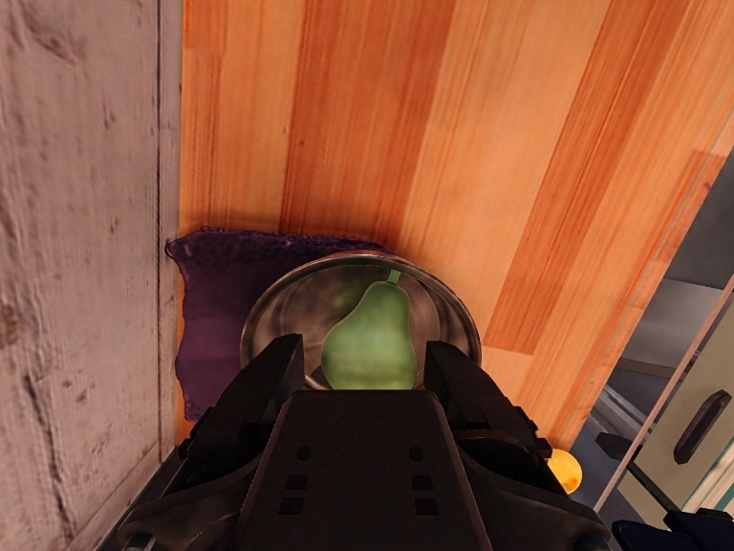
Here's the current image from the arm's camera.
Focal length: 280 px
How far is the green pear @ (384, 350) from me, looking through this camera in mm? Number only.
103
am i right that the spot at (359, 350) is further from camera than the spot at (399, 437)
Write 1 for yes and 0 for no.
1
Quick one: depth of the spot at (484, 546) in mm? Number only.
28
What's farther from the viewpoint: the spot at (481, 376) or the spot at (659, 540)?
spot at (659, 540)
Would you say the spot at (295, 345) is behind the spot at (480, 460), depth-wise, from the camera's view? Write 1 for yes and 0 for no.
1
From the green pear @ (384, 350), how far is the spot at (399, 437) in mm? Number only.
63
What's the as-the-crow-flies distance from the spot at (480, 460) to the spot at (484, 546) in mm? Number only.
41
